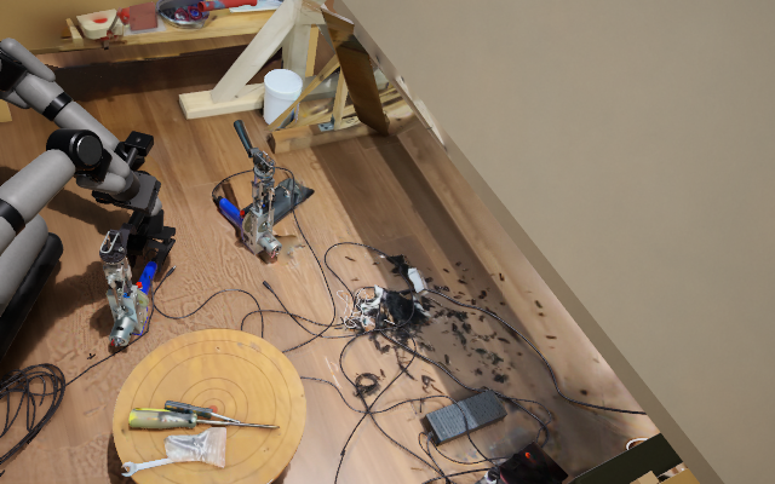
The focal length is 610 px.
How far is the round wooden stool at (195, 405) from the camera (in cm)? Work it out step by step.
Actual size ≈ 34.5 cm
Opposite edges: (115, 405), (306, 405)
Size in pixels = 306 - 115 = 191 px
Depth = focal length × actual size / size in pixels = 610 × 34.5 / 191 = 110.2 cm
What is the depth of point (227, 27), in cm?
171.2
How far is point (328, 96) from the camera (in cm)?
196.0
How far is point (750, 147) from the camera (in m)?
0.747
